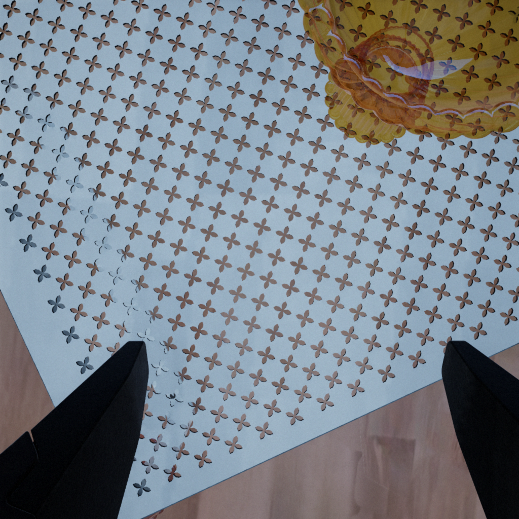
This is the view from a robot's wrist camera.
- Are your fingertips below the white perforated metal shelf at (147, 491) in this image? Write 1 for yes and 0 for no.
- 0
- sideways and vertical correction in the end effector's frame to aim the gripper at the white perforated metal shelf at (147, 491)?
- left 0.051 m / down 0.101 m
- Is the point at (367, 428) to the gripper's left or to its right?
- right
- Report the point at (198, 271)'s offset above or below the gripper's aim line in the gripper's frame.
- down 0.027 m
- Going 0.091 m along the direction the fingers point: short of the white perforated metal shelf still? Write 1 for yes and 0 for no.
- 0
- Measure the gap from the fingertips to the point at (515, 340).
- around 0.125 m
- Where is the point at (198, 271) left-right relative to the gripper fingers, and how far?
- left 0.032 m
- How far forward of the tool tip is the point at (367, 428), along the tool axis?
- around 0.150 m
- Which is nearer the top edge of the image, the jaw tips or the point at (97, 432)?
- the jaw tips
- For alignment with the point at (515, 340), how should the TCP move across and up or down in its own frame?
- right 0.091 m / down 0.050 m
